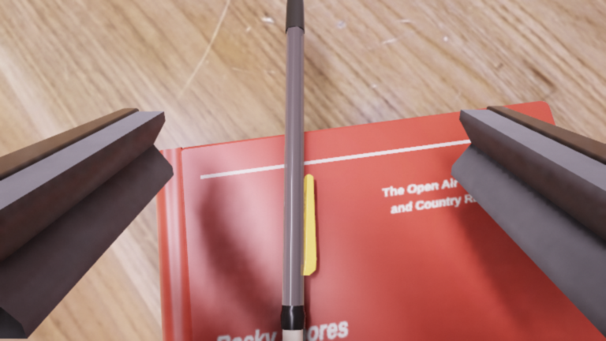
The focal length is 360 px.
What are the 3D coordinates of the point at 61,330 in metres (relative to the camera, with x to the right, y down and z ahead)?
(-0.108, 0.072, 0.164)

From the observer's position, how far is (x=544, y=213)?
2.73 inches

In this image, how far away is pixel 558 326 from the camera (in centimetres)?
12.7

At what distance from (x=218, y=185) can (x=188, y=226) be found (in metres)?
0.018

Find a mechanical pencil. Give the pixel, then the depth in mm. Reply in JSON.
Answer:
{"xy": [301, 232], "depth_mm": 128}

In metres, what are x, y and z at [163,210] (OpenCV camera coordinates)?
(-0.052, 0.015, 0.137)

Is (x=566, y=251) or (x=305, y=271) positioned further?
(x=305, y=271)

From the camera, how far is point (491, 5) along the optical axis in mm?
201

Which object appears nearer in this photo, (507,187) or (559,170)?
(559,170)

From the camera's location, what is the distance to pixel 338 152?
0.142 metres

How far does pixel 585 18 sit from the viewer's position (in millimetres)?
198

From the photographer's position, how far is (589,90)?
188 millimetres

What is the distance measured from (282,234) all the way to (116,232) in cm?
6.7

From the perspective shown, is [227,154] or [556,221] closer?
[556,221]

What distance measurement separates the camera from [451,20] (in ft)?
0.653

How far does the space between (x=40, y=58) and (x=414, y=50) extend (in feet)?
0.660

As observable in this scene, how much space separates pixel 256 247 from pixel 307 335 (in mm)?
35

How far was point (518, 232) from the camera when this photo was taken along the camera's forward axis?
7.3cm
